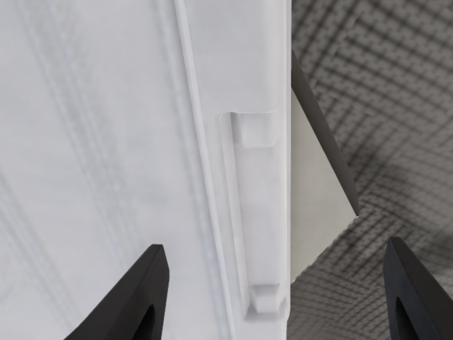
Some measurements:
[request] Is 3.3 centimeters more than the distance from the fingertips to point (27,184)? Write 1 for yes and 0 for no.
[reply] 0
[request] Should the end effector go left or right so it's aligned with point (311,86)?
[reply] Right, I think.
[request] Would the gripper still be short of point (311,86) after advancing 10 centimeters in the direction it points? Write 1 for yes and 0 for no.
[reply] 1
